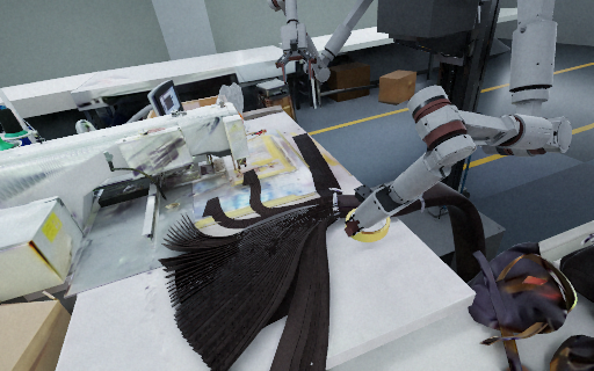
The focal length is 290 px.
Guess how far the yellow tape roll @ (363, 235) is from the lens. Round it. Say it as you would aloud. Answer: sixty-one centimetres
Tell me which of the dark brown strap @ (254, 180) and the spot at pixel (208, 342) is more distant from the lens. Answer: the dark brown strap @ (254, 180)
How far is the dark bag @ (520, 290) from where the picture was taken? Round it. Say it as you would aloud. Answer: fifty-eight centimetres
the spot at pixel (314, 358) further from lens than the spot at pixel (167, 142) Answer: no
